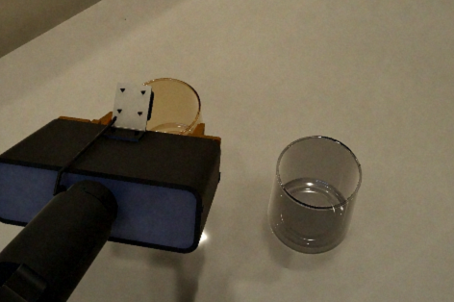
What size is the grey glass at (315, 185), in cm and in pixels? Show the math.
True size ≈ 10.9 cm
Edge pixels: (299, 252), (327, 137)
Size in the image = √((327 - 299)² + (252 - 137)²) = 118 px
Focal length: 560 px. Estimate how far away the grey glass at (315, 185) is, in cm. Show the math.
Depth = focal length × true size / size in the image = 560 × 10.9 / 118 = 51.7 cm
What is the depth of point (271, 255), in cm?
51.9
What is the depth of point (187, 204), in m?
0.348
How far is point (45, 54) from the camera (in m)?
0.683
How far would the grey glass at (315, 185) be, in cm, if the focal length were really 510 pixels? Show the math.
Depth = focal length × true size / size in the image = 510 × 10.9 / 118 = 47.1 cm
